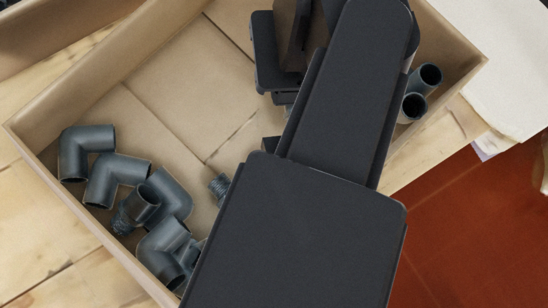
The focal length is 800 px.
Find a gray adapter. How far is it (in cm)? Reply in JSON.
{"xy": [144, 200], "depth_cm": 64.8}
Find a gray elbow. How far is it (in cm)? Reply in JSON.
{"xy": [98, 186], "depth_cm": 66.3}
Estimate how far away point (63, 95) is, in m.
0.629
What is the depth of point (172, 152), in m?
0.706
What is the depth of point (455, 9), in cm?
79.1
